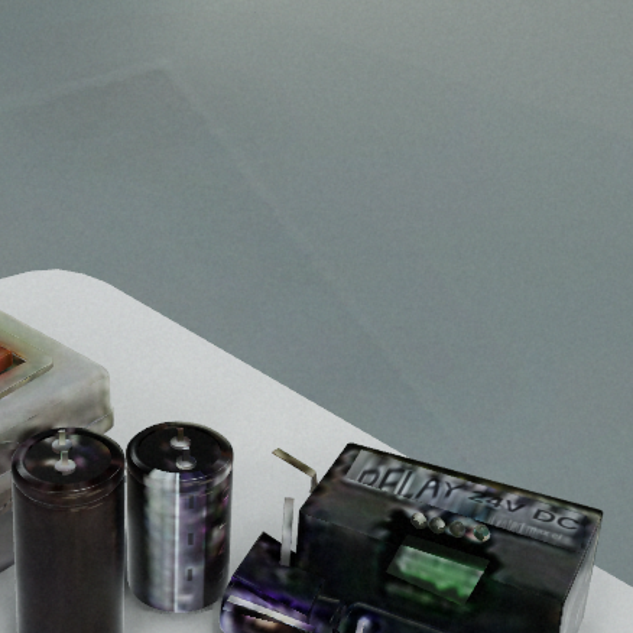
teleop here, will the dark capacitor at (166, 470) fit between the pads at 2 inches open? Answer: yes
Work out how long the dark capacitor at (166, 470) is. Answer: ~2.1 inches
